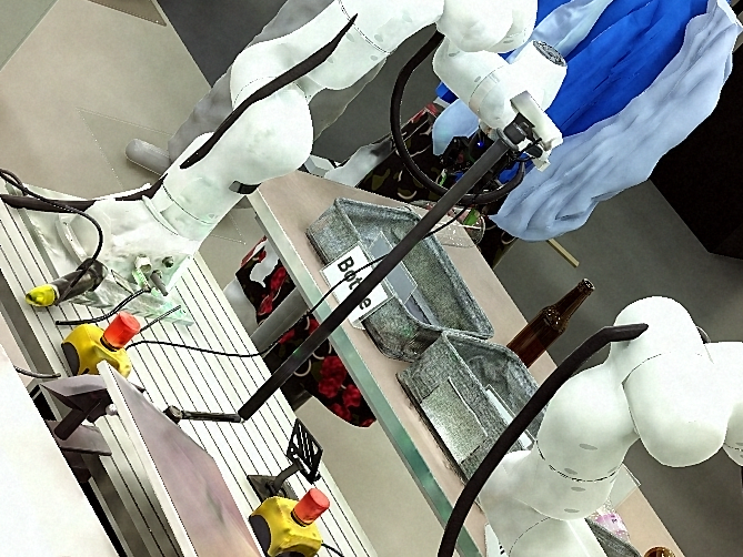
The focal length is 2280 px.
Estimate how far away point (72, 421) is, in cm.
299.8
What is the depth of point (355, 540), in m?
3.366
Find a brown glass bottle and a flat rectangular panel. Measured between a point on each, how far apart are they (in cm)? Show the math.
Brown glass bottle: pixel (535, 330), depth ≈ 383.2 cm
Flat rectangular panel: pixel (189, 513), depth ≈ 277.8 cm
Gap in the image plane ≈ 50.6 cm
Depth gap = 383.2 − 277.8 = 105.4 cm
Distance = √(gap in the image plane² + depth gap²) = √(50.6² + 105.4²) = 116.9 cm
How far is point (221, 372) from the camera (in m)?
3.464
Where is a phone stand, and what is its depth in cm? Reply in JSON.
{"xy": [259, 486], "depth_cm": 327.9}
